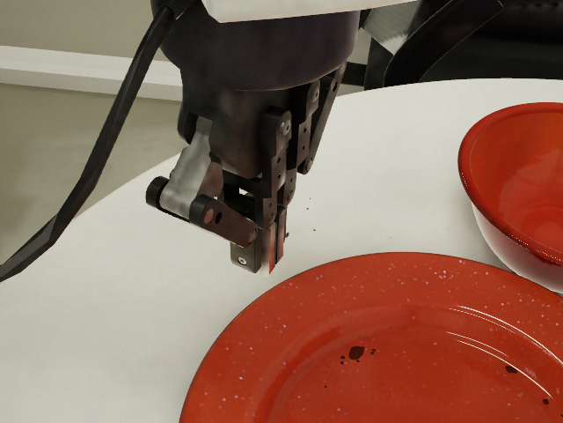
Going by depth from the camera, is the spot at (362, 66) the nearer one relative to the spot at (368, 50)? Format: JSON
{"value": true}
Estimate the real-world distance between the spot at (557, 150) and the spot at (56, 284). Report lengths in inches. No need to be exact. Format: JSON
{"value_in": 15}
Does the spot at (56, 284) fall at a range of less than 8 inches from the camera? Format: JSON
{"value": false}
